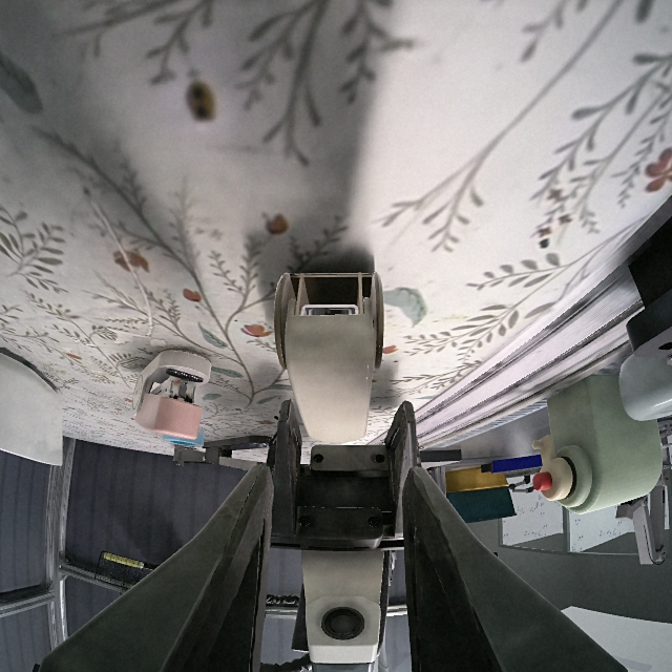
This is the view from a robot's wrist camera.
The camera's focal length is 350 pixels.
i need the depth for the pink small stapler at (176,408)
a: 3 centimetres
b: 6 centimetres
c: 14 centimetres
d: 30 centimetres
c
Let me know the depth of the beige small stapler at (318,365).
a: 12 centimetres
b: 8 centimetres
b
